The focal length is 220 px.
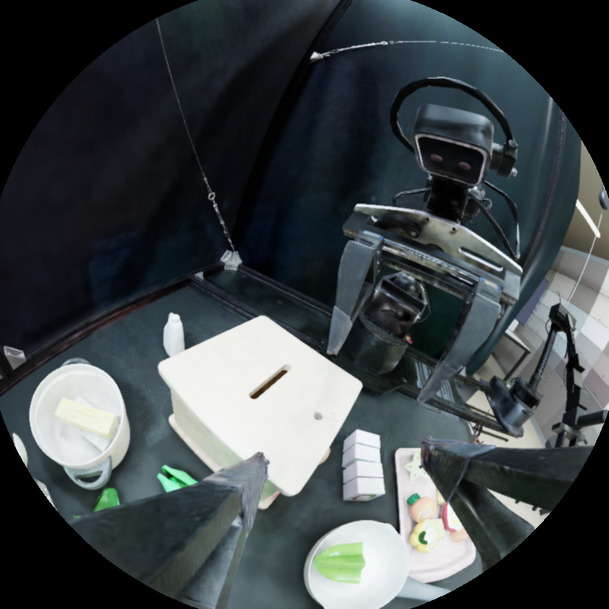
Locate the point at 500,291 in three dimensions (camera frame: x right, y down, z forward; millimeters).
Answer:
(133, -9, 109)

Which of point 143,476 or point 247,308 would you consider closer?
point 143,476

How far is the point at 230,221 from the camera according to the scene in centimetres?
54.4

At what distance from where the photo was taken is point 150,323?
12.58 inches

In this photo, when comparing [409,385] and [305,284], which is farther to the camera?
[305,284]

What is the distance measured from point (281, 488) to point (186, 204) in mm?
460

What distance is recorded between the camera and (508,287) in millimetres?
109

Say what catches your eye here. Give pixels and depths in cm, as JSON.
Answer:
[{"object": "yellow food", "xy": [96, 419], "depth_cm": 12.9}, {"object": "white block", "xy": [365, 492], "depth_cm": 17.7}, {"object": "green food", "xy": [330, 553], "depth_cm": 11.4}, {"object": "small white detergent bottle", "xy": [176, 336], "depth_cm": 27.1}, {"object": "toy food", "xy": [423, 503], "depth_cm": 16.7}]

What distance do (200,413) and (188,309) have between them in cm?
30.5

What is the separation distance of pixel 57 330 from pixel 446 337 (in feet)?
2.865

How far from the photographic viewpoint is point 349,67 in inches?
12.78

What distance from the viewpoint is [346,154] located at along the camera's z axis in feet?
1.429

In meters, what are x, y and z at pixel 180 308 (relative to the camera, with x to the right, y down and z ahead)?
(-0.240, 0.008, 0.384)

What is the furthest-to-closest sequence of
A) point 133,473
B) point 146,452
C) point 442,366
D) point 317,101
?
point 317,101 > point 146,452 > point 133,473 > point 442,366

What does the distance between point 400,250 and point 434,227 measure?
33mm

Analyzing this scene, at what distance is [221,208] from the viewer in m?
0.479

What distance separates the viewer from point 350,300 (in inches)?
5.68

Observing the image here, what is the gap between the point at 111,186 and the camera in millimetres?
194
